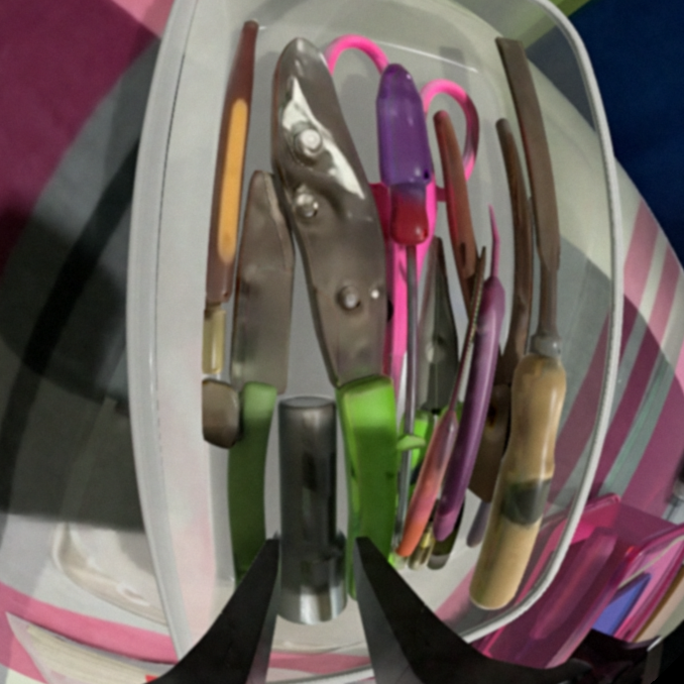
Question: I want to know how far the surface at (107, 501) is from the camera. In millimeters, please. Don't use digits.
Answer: One hundred twenty-six millimetres

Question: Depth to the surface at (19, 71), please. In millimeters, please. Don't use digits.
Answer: Eighty-four millimetres

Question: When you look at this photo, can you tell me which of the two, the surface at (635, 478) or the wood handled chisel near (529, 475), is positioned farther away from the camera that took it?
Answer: The surface at (635, 478)

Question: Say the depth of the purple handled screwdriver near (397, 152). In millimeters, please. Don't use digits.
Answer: One hundred eleven millimetres

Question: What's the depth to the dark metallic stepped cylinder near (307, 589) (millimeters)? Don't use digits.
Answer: One hundred eighteen millimetres

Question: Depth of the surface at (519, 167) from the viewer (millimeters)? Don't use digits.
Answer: One hundred forty-one millimetres

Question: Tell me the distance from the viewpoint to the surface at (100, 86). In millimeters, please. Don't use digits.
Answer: Ninety-nine millimetres

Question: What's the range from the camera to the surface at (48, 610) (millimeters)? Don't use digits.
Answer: One hundred twenty-three millimetres

